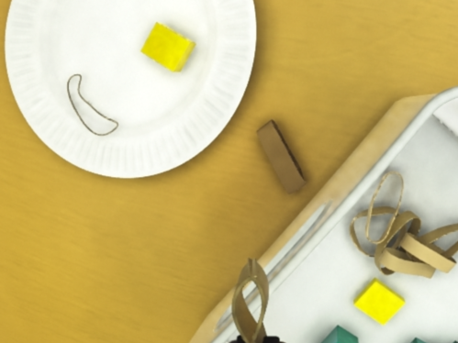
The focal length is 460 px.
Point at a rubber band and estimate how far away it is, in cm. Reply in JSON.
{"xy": [270, 146], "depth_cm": 34.4}
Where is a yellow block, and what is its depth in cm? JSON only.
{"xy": [377, 295], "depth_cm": 34.9}
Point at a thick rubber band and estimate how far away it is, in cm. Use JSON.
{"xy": [434, 259], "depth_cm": 32.0}
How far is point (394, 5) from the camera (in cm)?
33.4
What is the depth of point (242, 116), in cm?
35.5
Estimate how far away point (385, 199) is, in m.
0.349
